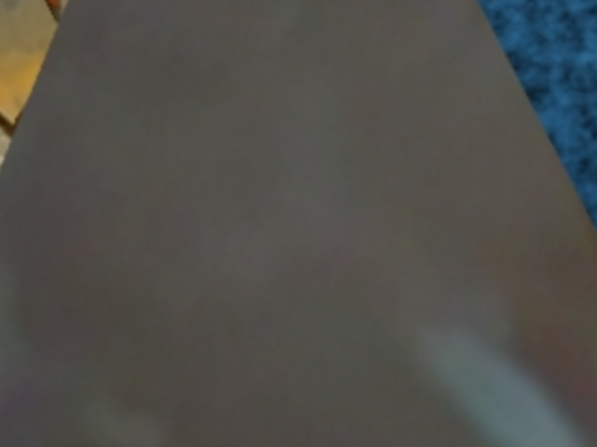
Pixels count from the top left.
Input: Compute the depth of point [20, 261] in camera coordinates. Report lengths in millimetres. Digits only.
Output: 104
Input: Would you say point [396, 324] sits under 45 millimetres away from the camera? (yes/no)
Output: no
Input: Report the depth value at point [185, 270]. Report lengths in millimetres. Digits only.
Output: 103
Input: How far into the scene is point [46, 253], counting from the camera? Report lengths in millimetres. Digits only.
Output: 104
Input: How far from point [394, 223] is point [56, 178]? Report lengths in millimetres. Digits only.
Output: 35
